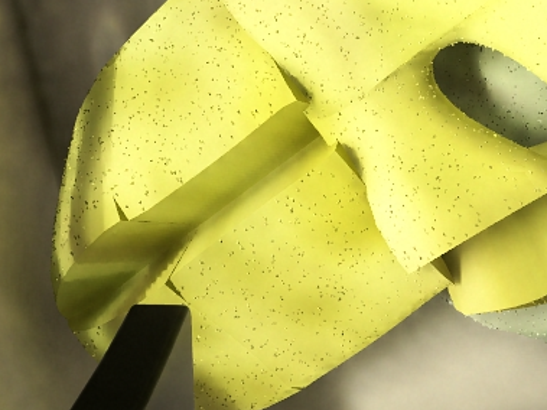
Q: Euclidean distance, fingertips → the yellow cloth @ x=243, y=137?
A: about 6.4 inches
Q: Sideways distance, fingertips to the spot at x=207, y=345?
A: 2.3 inches to the left
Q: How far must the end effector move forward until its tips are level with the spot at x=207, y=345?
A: about 6.5 inches
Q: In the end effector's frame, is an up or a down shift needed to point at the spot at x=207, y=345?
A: down
